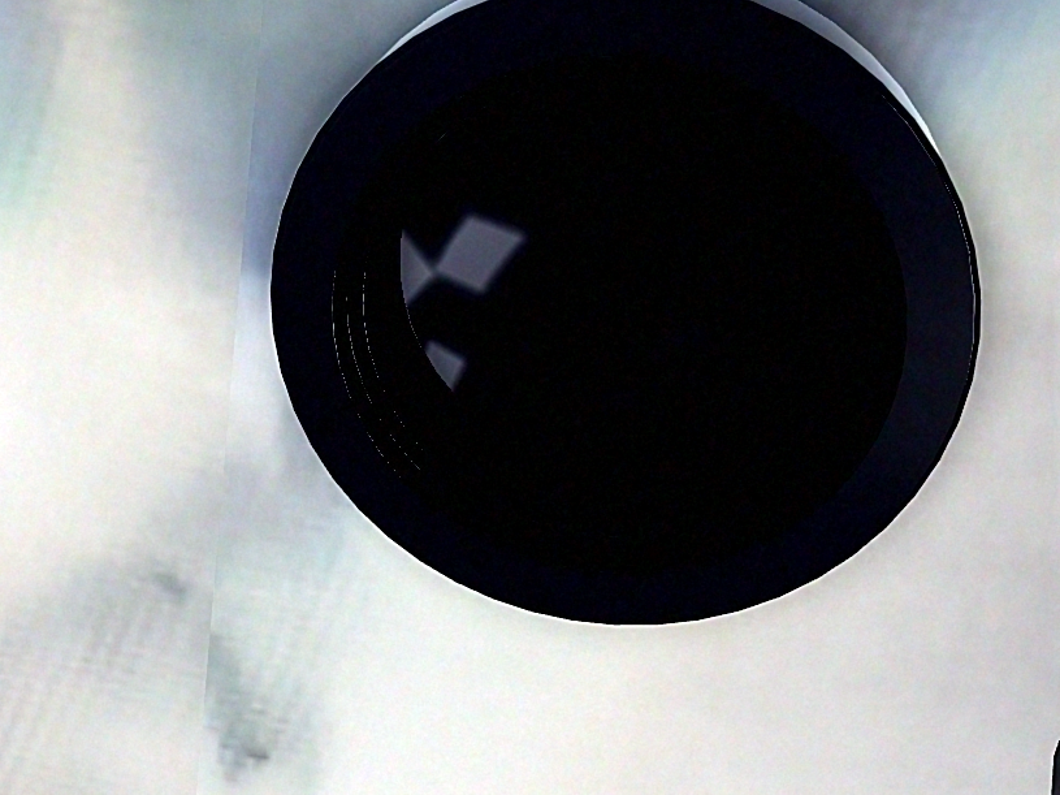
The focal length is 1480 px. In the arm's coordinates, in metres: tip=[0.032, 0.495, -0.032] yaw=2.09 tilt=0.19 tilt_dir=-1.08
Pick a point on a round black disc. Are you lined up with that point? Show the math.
Round black disc: pixel (563, 354)
Where the gripper would land: (567, 325)
Gap right in the picture ~ -0.001 m
Gap up in the picture ~ -0.003 m
Picture right, in the arm's axes = (cos(yaw), sin(yaw)) = (cos(2.09), sin(2.09)) = (-0.496, 0.868)
Picture up, in the arm's axes = (-sin(yaw), cos(yaw)) = (-0.868, -0.496)
Move = gap right * picture right + gap up * picture up = -0.001 * (-0.496, 0.868) + (-0.003) * (-0.868, -0.496) = (0.003, 0.001) m
New position = tip + move = (0.032, 0.495) + (0.003, 0.001) = (0.035, 0.496) m
Length of the move = sqrt(0.003**2 + 0.001**2) = 0.003 m
Lined up (within 0.02 m)? 0.003 < 0.02, so yes
